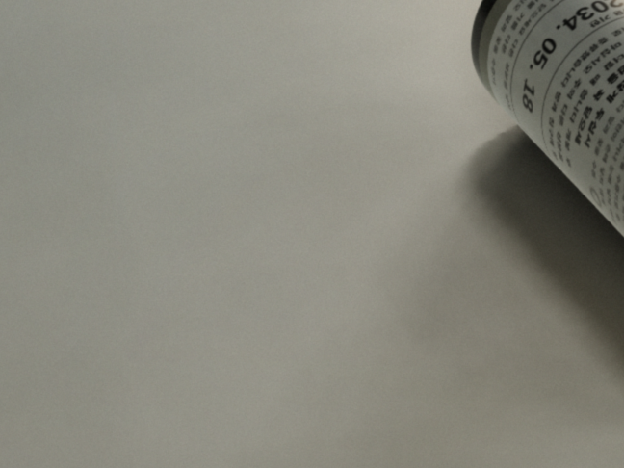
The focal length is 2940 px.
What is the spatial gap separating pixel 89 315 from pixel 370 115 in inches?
2.34

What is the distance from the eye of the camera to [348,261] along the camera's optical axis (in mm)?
354

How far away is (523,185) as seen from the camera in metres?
0.369

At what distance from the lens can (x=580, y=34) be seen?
355 mm

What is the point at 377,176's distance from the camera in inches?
14.63

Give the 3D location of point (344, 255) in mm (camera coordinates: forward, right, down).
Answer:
(355, 4, 3)

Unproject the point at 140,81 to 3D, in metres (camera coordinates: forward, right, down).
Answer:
(0.396, -0.023, -0.021)

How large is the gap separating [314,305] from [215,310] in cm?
1.2

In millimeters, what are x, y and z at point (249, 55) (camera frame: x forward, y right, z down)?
(402, -8, -24)

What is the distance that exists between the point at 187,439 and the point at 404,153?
0.228 feet

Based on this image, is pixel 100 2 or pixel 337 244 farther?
pixel 100 2

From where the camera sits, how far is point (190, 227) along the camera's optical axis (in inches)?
14.23

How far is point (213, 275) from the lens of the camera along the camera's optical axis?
0.351 m

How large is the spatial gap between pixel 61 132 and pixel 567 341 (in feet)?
0.269

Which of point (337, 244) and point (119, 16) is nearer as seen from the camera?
point (337, 244)

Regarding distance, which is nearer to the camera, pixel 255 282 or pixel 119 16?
pixel 255 282

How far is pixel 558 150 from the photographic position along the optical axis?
0.355 m

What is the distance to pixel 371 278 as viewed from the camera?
350 mm

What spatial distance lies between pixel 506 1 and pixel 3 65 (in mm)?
74

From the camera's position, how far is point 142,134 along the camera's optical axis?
0.383 m
